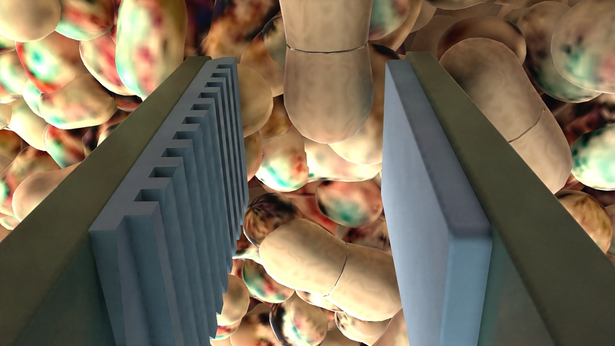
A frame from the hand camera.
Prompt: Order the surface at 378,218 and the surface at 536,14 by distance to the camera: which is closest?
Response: the surface at 536,14

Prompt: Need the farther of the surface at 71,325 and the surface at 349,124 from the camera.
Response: the surface at 349,124

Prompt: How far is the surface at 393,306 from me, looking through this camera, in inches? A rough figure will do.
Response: 4 inches

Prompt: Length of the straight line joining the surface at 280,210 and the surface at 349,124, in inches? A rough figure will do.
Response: 1 inch

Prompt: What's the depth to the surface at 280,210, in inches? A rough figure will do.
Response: 4 inches

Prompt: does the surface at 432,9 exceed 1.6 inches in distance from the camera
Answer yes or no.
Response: yes

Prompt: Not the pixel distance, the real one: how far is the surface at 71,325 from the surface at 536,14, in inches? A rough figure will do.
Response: 3 inches

